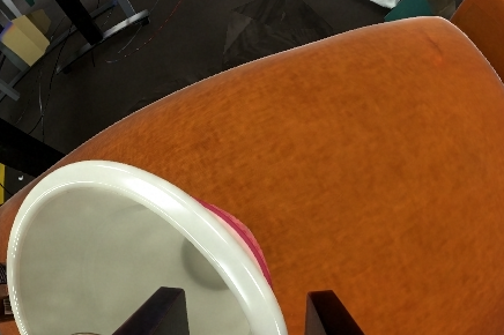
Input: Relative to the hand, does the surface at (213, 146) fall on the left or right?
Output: left
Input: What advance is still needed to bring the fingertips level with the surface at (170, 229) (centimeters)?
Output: 8.4 centimeters
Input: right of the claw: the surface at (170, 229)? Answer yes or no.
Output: no
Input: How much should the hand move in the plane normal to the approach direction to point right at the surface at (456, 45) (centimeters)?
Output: 30.4 centimeters to the right; 24.0 centimeters up
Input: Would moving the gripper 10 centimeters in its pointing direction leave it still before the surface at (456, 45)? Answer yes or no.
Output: yes
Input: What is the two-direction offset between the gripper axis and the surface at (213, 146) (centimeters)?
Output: 3.8 centimeters to the left; 7.9 centimeters up
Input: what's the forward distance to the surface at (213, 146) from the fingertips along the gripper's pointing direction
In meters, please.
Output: 0.154 meters
